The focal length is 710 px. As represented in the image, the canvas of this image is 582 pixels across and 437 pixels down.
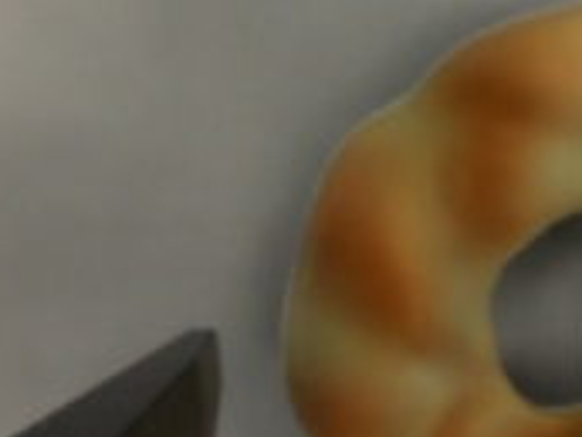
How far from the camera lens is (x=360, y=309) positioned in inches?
4.37

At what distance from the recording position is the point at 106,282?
0.138 meters

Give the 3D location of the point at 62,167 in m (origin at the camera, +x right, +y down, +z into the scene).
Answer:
(-0.041, -0.009, 0.135)

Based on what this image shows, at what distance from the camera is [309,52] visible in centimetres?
12.9

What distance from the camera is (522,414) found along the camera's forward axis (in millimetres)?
116

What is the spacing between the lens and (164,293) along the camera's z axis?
13.8 centimetres

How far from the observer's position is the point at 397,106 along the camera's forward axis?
11.3 cm

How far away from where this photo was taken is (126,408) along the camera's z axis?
0.078 metres

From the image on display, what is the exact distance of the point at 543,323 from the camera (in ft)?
0.440

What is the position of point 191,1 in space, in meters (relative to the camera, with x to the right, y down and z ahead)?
(-0.017, -0.038, 0.129)

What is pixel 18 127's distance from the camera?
13.4 cm
